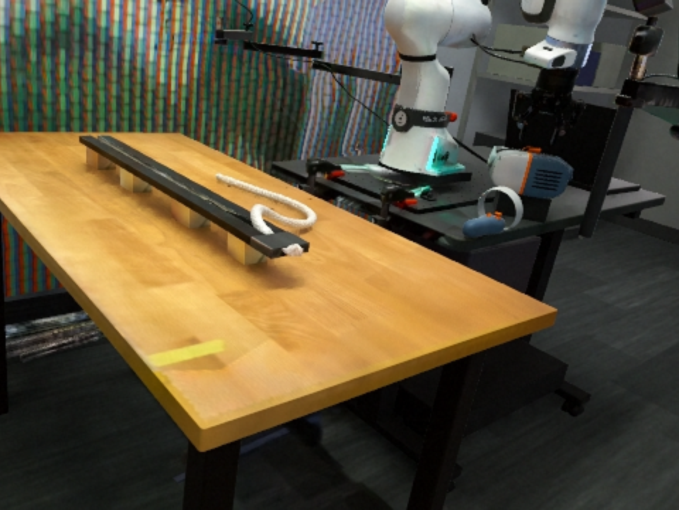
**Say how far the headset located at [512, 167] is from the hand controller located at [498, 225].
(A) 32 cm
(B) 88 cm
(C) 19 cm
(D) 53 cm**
(C)

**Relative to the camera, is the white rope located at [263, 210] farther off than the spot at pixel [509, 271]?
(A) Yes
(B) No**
(B)

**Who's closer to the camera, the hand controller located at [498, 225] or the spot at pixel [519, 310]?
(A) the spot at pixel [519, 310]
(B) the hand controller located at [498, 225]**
(A)

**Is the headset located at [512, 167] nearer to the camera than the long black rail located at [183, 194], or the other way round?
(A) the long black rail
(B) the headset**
(A)

